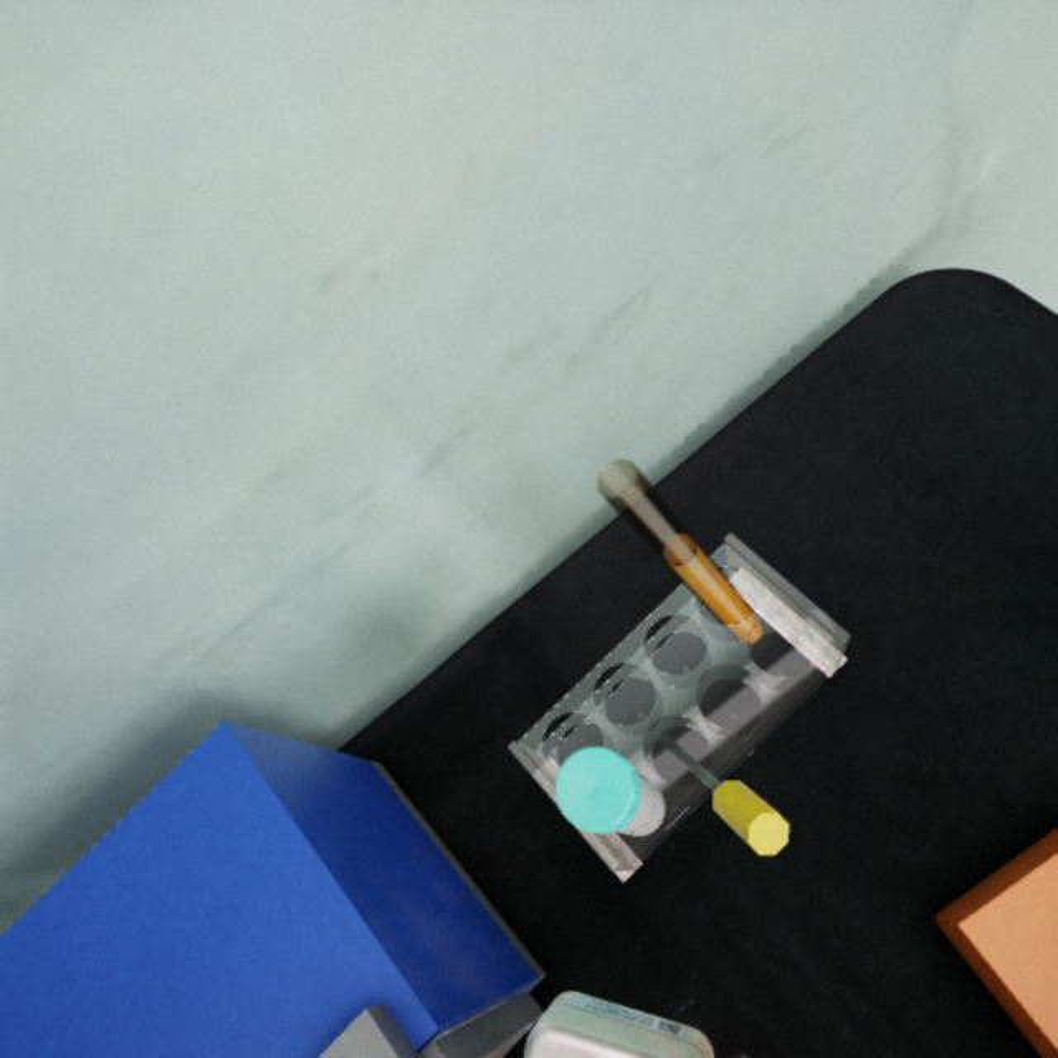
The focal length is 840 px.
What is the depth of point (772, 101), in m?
0.351
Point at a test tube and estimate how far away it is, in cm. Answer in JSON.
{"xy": [668, 529], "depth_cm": 35.2}
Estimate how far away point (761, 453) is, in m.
0.516
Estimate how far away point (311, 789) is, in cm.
37.5
